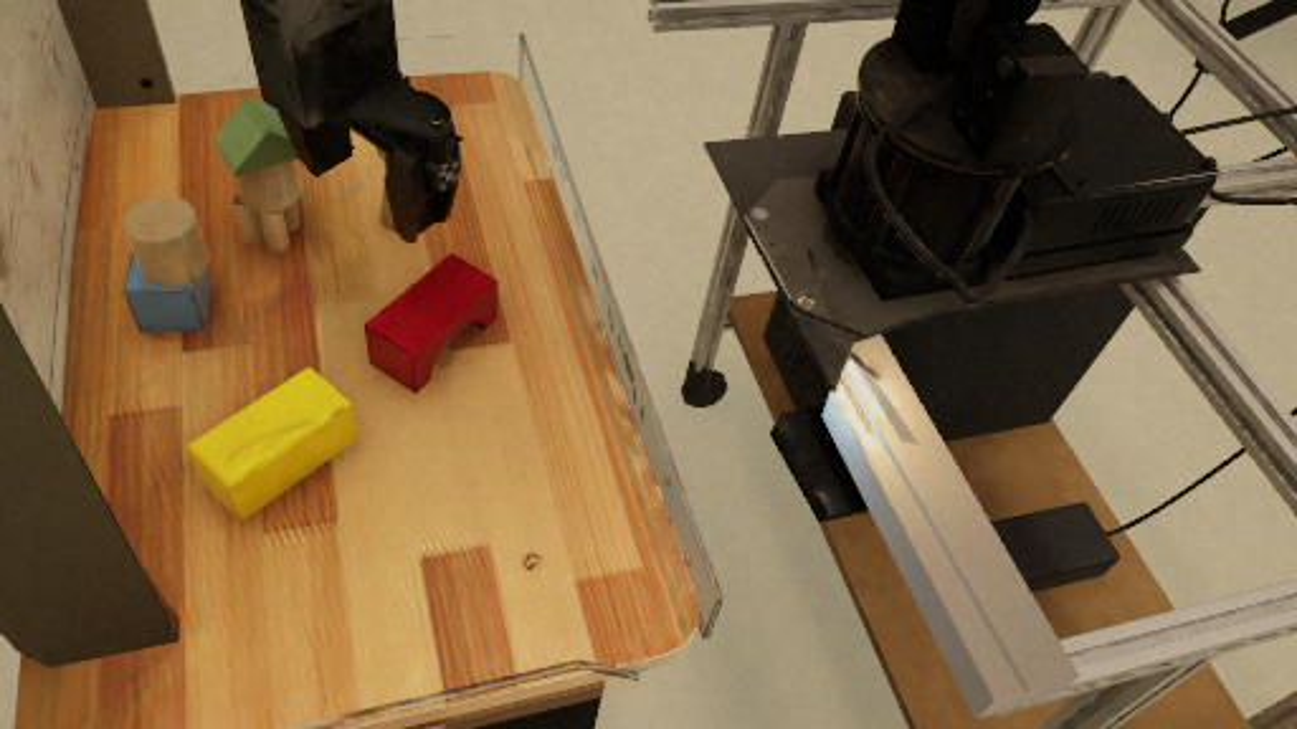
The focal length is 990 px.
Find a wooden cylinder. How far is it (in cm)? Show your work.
Pixel: (153, 244)
Edges: (152, 198), (181, 285)
Span in the image = √((181 − 152)² + (285 − 198)²) = 92 px
Actual span ≈ 4.0 cm
Distance from the camera = focal length × actual span / span in the image = 990 × 4.0 / 92 = 43.0 cm
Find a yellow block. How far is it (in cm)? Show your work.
Pixel: (244, 477)
Edges: (208, 488), (339, 394)
Span in the image = √((339 − 208)² + (488 − 394)²) = 161 px
Actual span ≈ 6.3 cm
Distance from the camera = focal length × actual span / span in the image = 990 × 6.3 / 161 = 38.7 cm
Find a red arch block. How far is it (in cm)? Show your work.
Pixel: (429, 317)
Edges: (380, 369), (483, 273)
Span in the image = √((483 − 380)² + (369 − 273)²) = 141 px
Actual span ≈ 6.6 cm
Distance from the camera = focal length × actual span / span in the image = 990 × 6.6 / 141 = 46.3 cm
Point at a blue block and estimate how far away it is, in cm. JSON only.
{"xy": [155, 307], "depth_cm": 45.1}
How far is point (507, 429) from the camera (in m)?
0.46
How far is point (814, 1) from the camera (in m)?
0.75
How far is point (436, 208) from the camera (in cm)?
42.4
